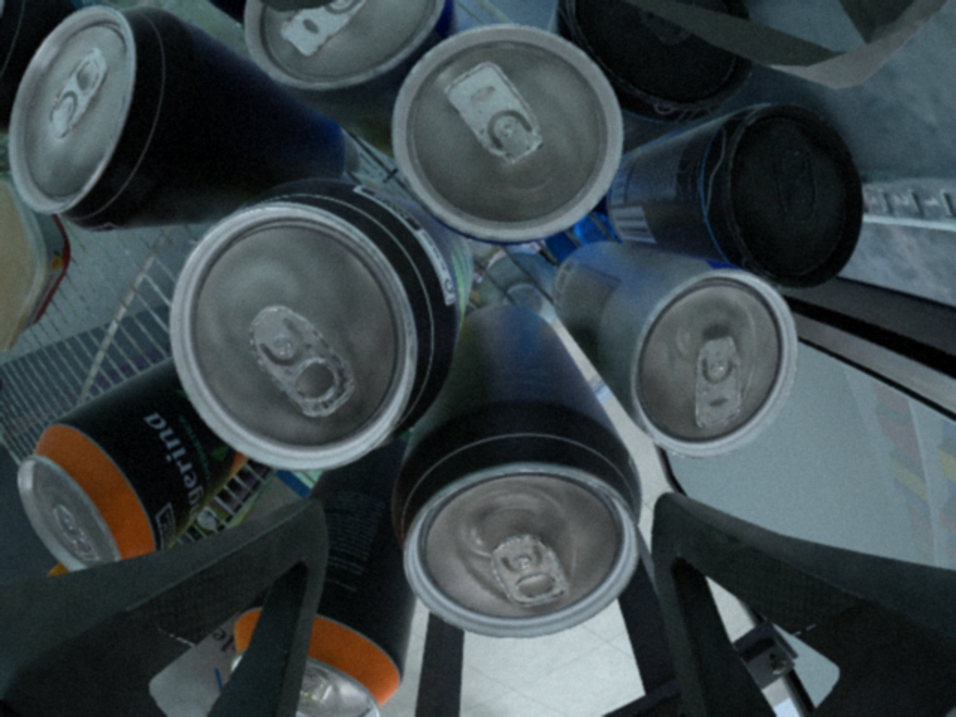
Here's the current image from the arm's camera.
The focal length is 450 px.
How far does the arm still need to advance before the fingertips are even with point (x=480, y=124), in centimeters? 2.5
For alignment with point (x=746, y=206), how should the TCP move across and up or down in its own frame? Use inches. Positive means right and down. 2.8, -2.7
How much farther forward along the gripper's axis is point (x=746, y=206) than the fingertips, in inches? 1.3
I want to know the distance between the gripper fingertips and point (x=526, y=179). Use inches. 3.0
